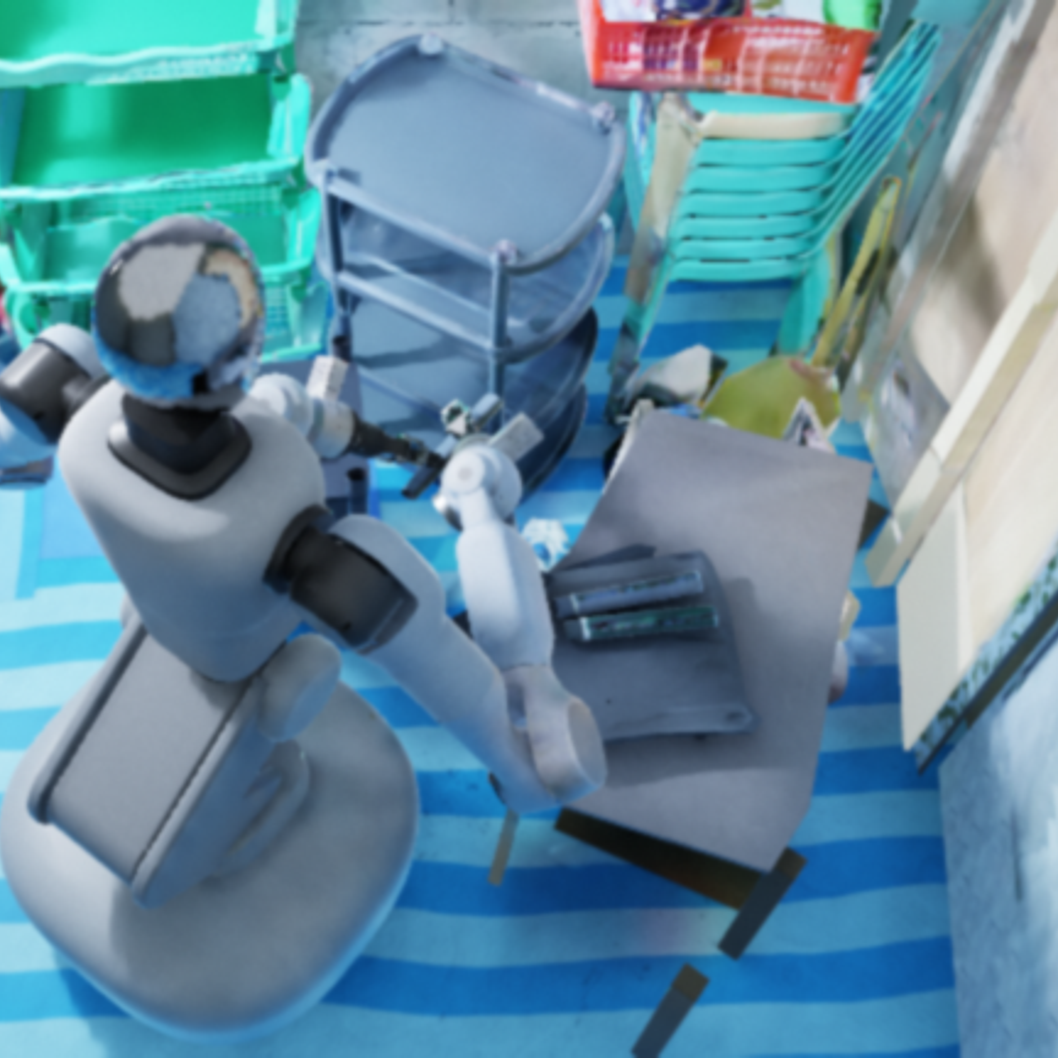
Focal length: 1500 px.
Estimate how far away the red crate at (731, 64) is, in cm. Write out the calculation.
Actual size ≈ 41.1 cm
Edges: (583, 38), (876, 59)
Size in the image = √((876 − 583)² + (59 − 38)²) = 294 px
Distance from the camera = focal length × actual size ÷ size in the image = 1500 × 41.1 ÷ 294 = 209.7 cm
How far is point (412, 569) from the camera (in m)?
1.491
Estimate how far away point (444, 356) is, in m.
2.574
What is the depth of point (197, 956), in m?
2.029
